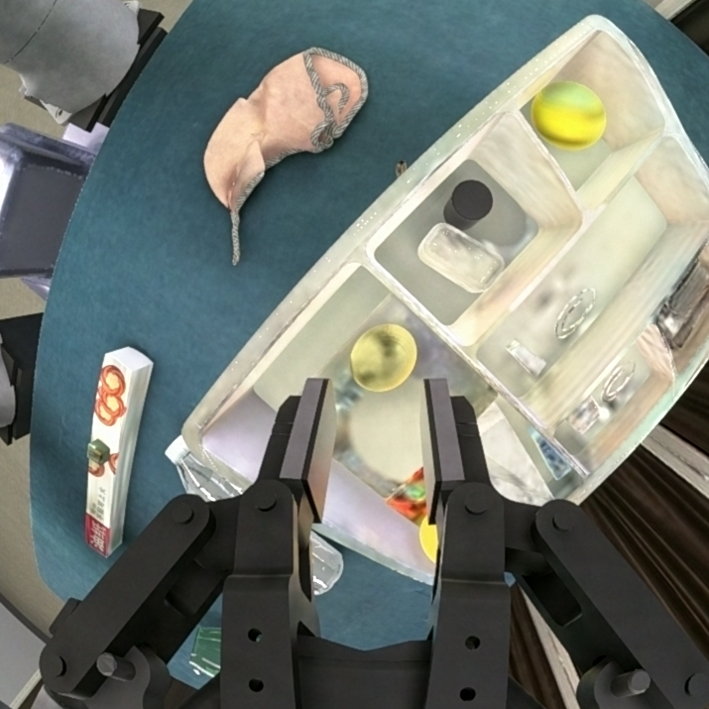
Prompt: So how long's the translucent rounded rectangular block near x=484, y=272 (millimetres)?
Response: 31 mm

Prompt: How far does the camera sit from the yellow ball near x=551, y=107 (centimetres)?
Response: 12.3 cm

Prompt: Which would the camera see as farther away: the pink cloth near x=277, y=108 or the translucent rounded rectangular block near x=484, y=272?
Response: The pink cloth

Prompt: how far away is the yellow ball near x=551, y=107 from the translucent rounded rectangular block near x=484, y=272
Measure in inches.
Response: 2.9 in

